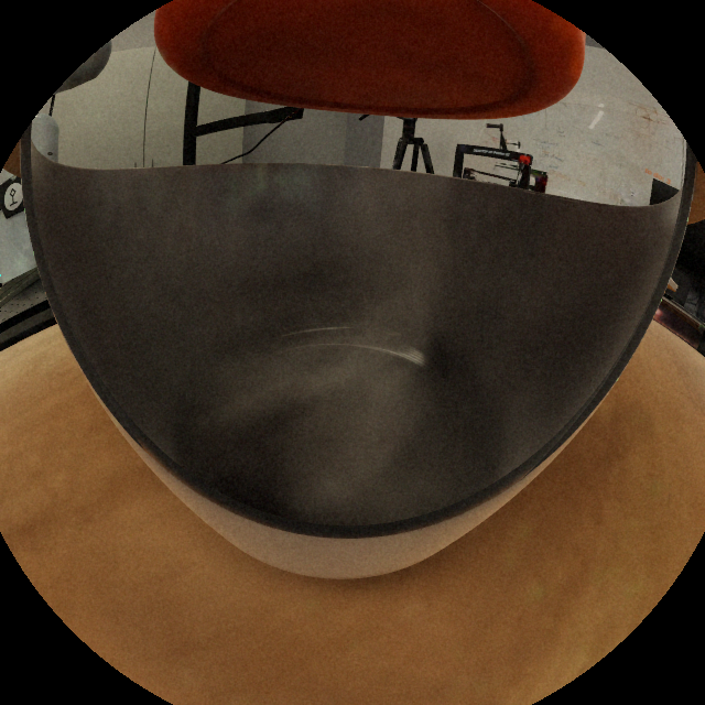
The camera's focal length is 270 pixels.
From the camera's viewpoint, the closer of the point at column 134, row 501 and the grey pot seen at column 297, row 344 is the point at column 134, row 501.
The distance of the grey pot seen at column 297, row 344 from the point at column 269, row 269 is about 2.6 centimeters.
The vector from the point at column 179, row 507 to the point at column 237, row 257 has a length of 6.2 centimeters.
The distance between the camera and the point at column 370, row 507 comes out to 4.4 centimeters.
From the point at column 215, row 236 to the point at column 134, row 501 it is 6.5 centimeters.
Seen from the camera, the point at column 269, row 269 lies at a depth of 7.5 centimeters.
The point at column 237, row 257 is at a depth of 6.6 centimeters.
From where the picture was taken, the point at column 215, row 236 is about 5.8 centimeters away.
